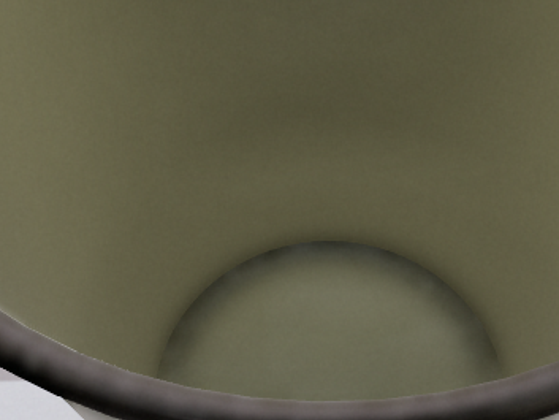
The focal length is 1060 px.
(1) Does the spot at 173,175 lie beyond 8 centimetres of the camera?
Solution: Yes.
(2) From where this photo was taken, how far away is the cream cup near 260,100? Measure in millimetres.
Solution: 153 millimetres.
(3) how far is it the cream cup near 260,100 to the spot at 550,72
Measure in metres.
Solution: 0.043 metres.
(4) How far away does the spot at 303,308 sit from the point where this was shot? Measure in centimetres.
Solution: 17.8 centimetres.
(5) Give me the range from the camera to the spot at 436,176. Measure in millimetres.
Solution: 160 millimetres.
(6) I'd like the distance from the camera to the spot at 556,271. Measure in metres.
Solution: 0.143 metres.
